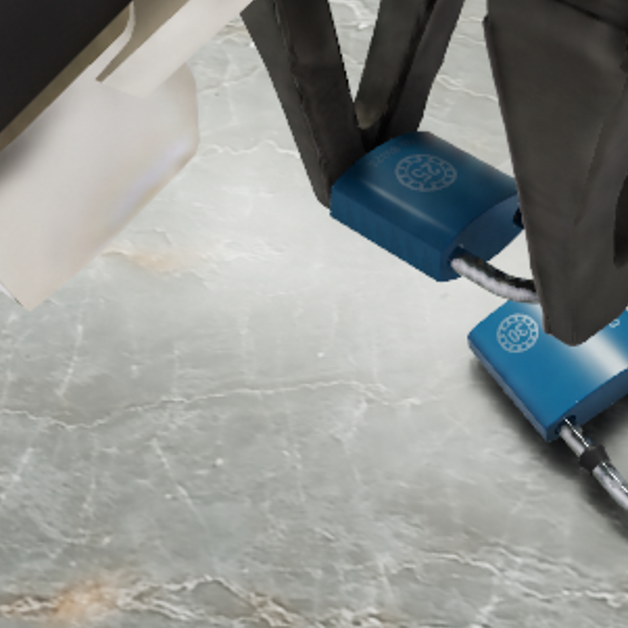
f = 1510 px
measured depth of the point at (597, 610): 0.357 m
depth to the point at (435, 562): 0.368 m
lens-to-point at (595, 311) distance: 0.229 m
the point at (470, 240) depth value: 0.241 m
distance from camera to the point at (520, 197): 0.207 m
